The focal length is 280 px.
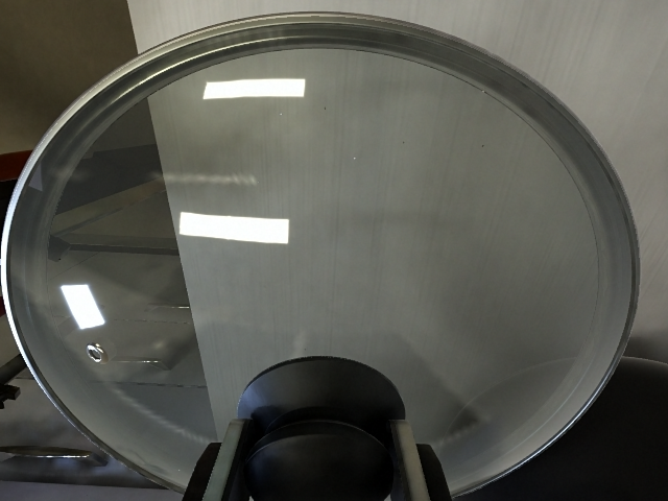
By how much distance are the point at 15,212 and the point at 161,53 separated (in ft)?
0.233

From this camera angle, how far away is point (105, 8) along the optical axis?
0.887m

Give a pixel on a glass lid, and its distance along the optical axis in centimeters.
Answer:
(424, 200), 7.9 centimeters

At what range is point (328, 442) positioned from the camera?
0.249ft

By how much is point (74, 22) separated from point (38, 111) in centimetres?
34.4

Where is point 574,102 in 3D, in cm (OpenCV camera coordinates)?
(13.3, -8.1, 15.7)

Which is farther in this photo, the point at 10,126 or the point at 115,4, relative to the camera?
the point at 10,126

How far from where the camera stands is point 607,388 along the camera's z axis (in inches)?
7.16

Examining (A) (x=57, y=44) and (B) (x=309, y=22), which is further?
(A) (x=57, y=44)

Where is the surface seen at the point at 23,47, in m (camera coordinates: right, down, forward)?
(-1.020, -0.667, 0.936)

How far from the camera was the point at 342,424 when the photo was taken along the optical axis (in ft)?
0.264

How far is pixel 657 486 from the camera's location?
139mm

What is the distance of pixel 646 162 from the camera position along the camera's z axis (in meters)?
0.169

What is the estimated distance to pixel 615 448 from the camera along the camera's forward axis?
0.513ft

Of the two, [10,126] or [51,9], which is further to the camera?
[10,126]

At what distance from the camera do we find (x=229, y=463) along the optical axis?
79mm

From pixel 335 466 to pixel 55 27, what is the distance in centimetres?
144.3

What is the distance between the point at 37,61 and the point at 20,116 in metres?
0.216
